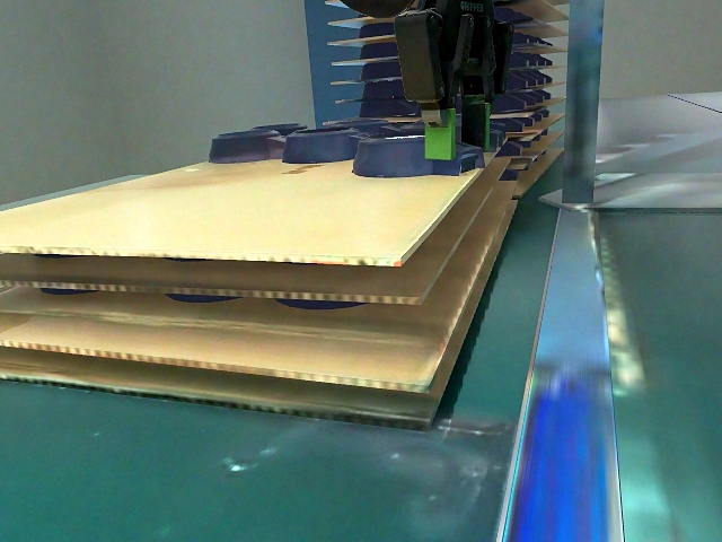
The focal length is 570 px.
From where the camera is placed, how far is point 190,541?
222 millimetres

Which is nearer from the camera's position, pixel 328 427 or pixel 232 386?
pixel 328 427

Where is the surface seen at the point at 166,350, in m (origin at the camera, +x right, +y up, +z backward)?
(-0.109, -0.045, -0.318)

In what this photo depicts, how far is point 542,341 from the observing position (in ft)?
1.178

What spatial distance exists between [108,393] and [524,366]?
9.80 inches

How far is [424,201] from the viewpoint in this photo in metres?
0.361

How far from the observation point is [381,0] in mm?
521

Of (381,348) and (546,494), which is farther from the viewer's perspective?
(381,348)

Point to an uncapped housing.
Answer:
[235,149]

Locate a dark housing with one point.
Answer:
(405, 160)

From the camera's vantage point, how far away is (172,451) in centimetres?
28.1

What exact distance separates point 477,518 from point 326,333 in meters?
0.135

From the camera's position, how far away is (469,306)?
0.418 metres

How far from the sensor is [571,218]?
0.651 meters

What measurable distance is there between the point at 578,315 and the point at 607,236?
225 millimetres

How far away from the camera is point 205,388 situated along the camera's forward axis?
1.078 feet

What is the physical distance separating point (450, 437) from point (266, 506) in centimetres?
9.3

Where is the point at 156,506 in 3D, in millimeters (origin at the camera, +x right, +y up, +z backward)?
(-88, -101, -243)

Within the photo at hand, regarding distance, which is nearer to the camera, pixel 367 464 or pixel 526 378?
pixel 367 464
